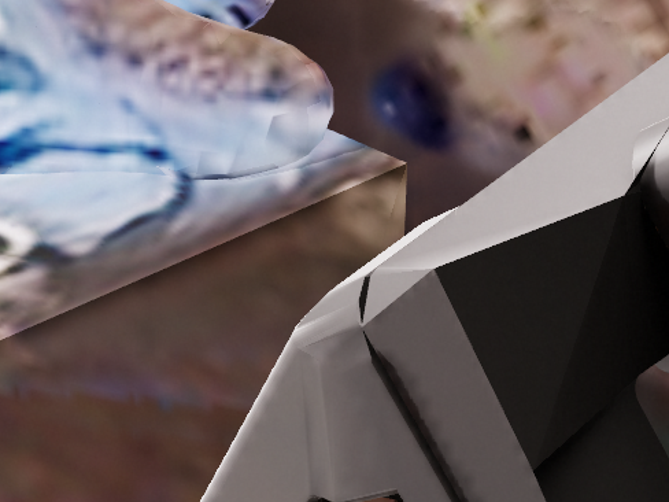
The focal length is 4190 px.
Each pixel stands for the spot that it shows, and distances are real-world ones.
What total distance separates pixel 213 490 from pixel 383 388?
3.7cm

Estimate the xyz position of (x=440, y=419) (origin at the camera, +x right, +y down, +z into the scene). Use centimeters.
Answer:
(0.9, 1.4, 34.0)

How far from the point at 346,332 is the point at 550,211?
0.066 ft

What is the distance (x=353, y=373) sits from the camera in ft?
1.122

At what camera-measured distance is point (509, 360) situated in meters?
0.337

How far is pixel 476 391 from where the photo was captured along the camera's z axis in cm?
33.7

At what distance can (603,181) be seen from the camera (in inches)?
13.80

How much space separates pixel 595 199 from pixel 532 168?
13 mm

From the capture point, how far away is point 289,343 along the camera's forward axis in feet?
1.140

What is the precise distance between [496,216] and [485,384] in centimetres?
1.9

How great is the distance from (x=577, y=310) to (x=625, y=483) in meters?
0.017

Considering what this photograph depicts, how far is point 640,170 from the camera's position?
34.6 centimetres

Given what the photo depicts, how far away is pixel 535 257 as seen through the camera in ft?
1.116

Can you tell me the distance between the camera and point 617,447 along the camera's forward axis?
35.0 cm

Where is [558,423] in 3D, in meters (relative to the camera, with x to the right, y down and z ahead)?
(0.018, 0.014, 0.340)

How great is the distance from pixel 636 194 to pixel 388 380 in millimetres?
26

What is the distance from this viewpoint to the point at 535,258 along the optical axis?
0.340 metres

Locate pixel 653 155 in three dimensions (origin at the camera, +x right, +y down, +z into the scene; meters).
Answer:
(0.026, -0.008, 0.347)
